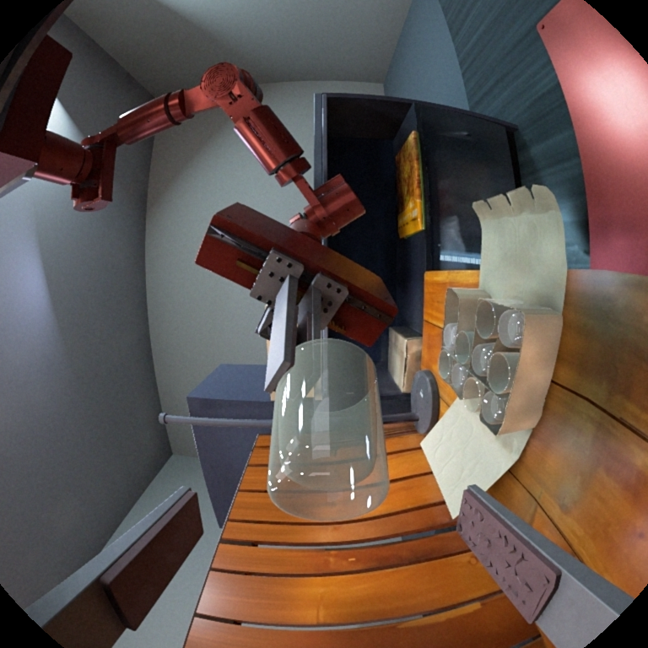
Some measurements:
Operator: What depth does the camera see the dark grey stand seen at x=424, y=411 at (centimetres)? No need to be exact.
Robot: Measured from the camera, the dark grey stand seen at x=424, y=411 is 65 centimeters away.
Operator: For this photo, is the spot at pixel x=229, y=611 or the flat yellow-orange package seen at x=411, y=197 closer to the camera?
Robot: The spot at pixel x=229, y=611 and the flat yellow-orange package seen at x=411, y=197 differ in depth, and the closer of them is the spot at pixel x=229, y=611.
Operator: What's the distance from my viewpoint to the spot at pixel x=402, y=503 (centimetres)? No need to be exact.
Robot: The depth of the spot at pixel x=402, y=503 is 46 centimeters.
Operator: From the camera, how far is the clear cup seen at x=342, y=458 (centimetres)? No need to be exact.
Robot: Measured from the camera, the clear cup seen at x=342, y=458 is 8 centimeters away.
Operator: How far is the closed brown cardboard box seen at x=400, y=368 from the dark grey stand seen at x=424, y=411 (centimetres)? No need to be exact.
Robot: Straight-line distance, the closed brown cardboard box seen at x=400, y=368 to the dark grey stand seen at x=424, y=411: 18 centimeters.
Operator: dist the flat yellow-orange package seen at x=411, y=197 to the spot at pixel x=397, y=553 (centimetres)? No need to be exact.
Robot: The flat yellow-orange package seen at x=411, y=197 and the spot at pixel x=397, y=553 are 87 centimeters apart.
Operator: Give an estimate of the distance between the clear cup seen at x=342, y=458 and the spot at pixel x=402, y=503. (Unit: centimetres) No need to be exact.
Robot: The distance of the clear cup seen at x=342, y=458 from the spot at pixel x=402, y=503 is about 51 centimeters.
Operator: distance camera the spot at pixel x=278, y=269
(Unit: centimetres) No need to be exact.
Robot: In camera coordinates, the spot at pixel x=278, y=269 has a depth of 19 centimeters.
